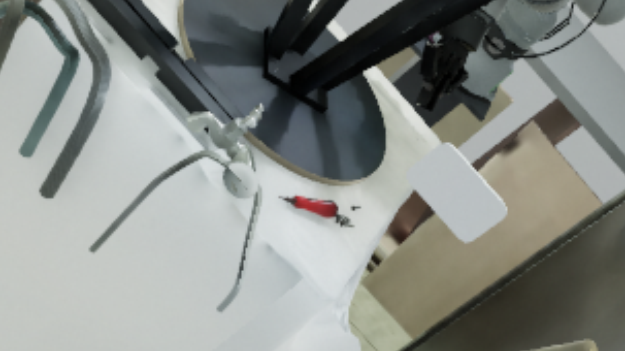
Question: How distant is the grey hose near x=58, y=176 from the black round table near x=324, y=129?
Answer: A string stretched from the black round table near x=324, y=129 to the grey hose near x=58, y=176 would measure 0.42 metres.

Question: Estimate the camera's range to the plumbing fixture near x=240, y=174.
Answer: From the viewpoint of this photo, the plumbing fixture near x=240, y=174 is 1.25 metres away.

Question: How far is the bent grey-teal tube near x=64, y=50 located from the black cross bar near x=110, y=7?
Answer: Taking depth into account, the bent grey-teal tube near x=64, y=50 and the black cross bar near x=110, y=7 are 0.09 metres apart.

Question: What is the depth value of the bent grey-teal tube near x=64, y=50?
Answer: The distance from the camera to the bent grey-teal tube near x=64, y=50 is 1.32 metres.

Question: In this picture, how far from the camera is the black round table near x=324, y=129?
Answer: The black round table near x=324, y=129 lies at roughly 1.58 metres from the camera.

